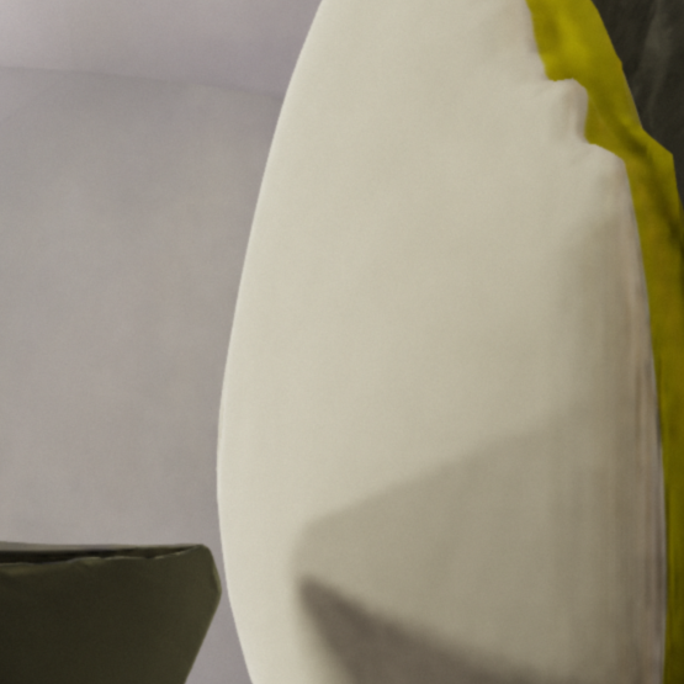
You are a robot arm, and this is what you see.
[request] Give the range difference of the surface at (231, 407) relative to the cream pillow seen at (515, 228).
[reply] 0.105 m
[request] the surface at (667, 4) or the surface at (380, 577) nearer to camera
[reply] the surface at (380, 577)
[request] How far off is the surface at (667, 4) from the surface at (231, 407)?
[reply] 0.185 m
[request] The cream pillow seen at (515, 228) and the surface at (280, 451): distance?
[reply] 0.072 m
